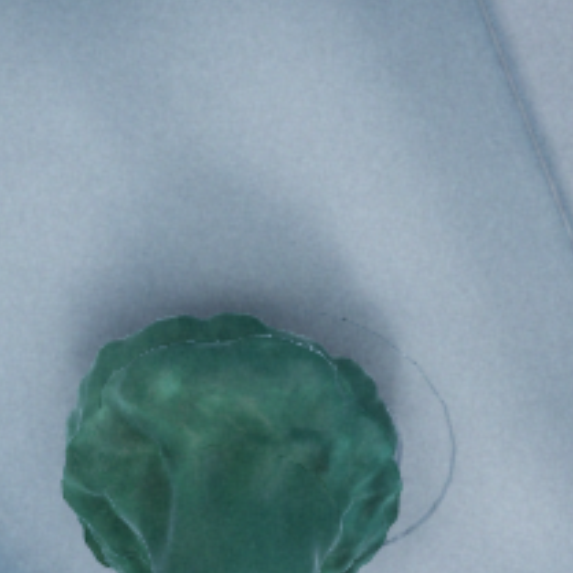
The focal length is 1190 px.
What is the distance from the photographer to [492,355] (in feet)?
0.574

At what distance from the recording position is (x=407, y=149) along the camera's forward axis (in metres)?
0.159

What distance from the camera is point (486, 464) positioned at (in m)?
0.186

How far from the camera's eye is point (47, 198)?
16.8 centimetres

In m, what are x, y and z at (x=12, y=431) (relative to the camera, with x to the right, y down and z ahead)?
(-0.042, 0.023, 0.191)

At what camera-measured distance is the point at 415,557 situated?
0.199 metres

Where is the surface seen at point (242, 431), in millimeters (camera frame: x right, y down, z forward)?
(-6, 19, 155)

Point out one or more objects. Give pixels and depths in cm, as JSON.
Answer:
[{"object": "green broccoli", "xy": [289, 500], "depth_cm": 15.5}]

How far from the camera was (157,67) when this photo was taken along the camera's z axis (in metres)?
0.157

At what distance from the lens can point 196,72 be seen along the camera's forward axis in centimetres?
15.7

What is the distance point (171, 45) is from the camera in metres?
0.155
